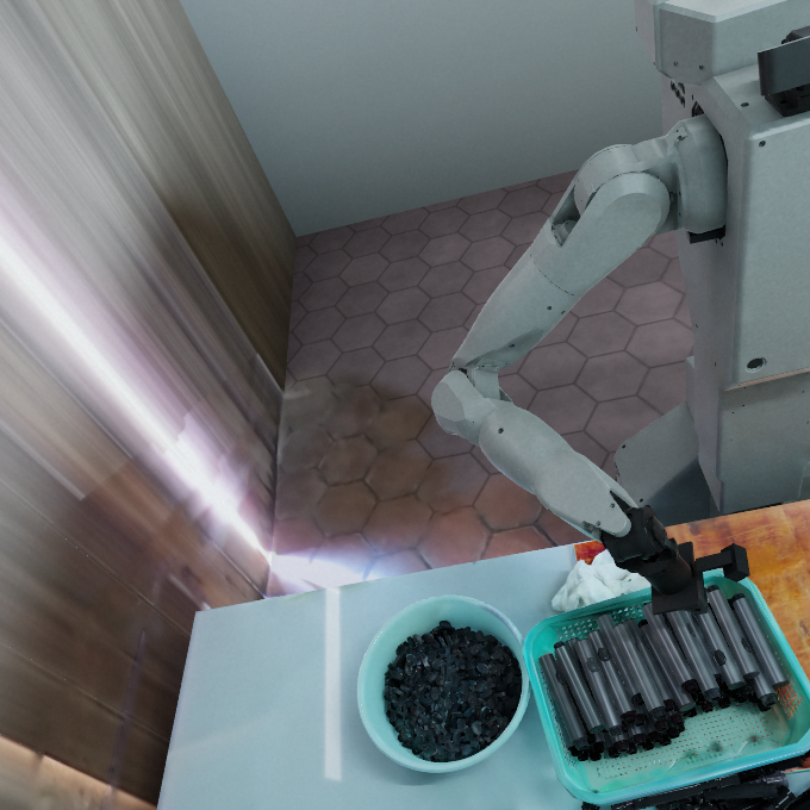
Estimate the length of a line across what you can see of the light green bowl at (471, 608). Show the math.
Actual size ≈ 30.4 cm
Opposite edges: (444, 595), (444, 771)
Apparent size = 771 − 595 = 176 px
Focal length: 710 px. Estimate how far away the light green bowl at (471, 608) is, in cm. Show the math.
Distance from the camera = focal length × actual size ÷ apparent size = 710 × 30.4 ÷ 176 = 122.6 cm
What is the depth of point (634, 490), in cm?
180.3
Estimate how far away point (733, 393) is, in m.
1.24
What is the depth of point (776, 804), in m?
0.98
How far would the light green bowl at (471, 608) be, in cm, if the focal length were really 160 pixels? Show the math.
Distance from the camera = focal length × actual size ÷ apparent size = 160 × 30.4 ÷ 176 = 27.6 cm
